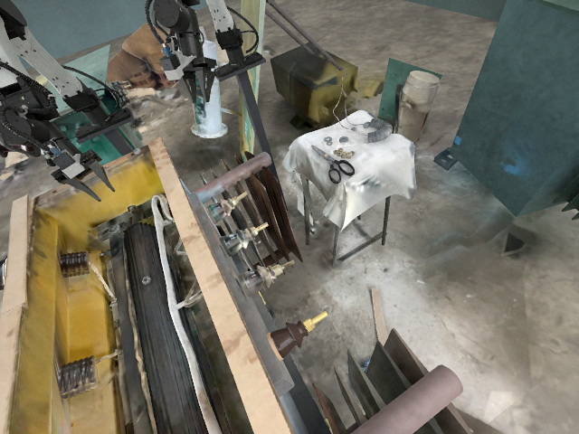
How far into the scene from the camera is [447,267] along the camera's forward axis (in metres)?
1.422

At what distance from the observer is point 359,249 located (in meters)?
1.495

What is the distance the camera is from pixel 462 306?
4.234 ft

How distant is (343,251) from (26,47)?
1478mm

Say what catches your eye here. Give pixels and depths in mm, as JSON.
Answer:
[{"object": "rusty radiator", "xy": [257, 165], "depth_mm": 905}, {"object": "small bushing", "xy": [213, 213], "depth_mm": 691}, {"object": "white cloth", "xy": [374, 184], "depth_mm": 986}, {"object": "shears", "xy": [329, 157], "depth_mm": 977}, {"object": "tan strip", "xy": [379, 316], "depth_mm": 1314}]

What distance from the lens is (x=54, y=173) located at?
1.988 ft

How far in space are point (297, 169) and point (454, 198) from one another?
44.45 inches

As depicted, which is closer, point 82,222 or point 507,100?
point 82,222

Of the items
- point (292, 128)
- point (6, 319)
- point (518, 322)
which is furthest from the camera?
point (292, 128)

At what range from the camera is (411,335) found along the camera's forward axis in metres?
1.250

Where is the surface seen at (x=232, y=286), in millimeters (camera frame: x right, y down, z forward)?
(-108, 133, 516)

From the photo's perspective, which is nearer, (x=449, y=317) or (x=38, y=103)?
(x=38, y=103)

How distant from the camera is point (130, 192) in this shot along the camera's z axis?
829 mm

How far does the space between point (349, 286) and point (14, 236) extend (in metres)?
1.309

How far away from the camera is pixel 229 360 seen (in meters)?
0.398

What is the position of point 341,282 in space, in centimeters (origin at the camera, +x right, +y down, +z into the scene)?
(28.3, 35.7, 146.3)

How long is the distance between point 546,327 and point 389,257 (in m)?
0.708

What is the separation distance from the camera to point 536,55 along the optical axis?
1082 millimetres
